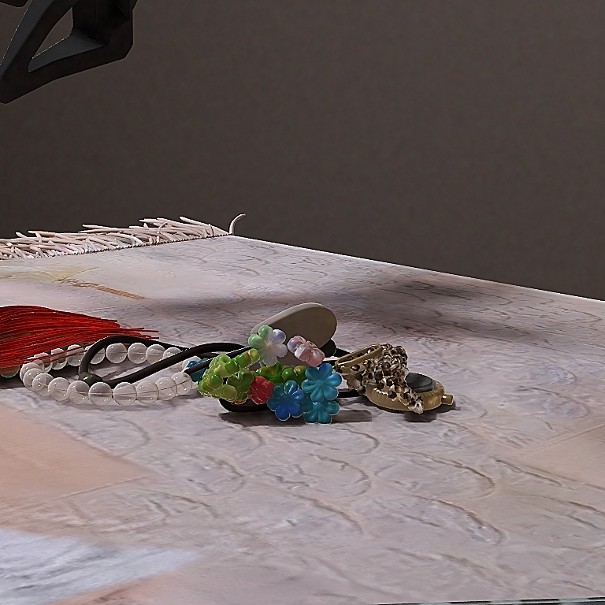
- Which is closer to where the photo was taken from, pixel (399,562) or the gold wristwatch at (386,360)? Tell me briefly.
- pixel (399,562)
- Which of the red knot tassel charm at (76,328) or the colourful flower bead bracelet at (254,383) is the shorter distance from the camera? Tell me briefly.
- That would be the colourful flower bead bracelet.
- Given pixel (46,423) and pixel (94,323), return the one farther from the camera. Tell me briefly.
- That's pixel (94,323).
- Guess how far the white bead bracelet at (59,387) is from the lens. Answer in inches. Tell me briefly.
- I'd say 16.5 inches.
- Between pixel (389,306) and pixel (223,543), which is further from where the shot was taken? Tell me briefly.
- Pixel (389,306), I'd say.
- Need depth of pixel (258,535) from the camera. Answer in inches. Tell me briefly.
- Pixel (258,535) sits about 12.4 inches away.
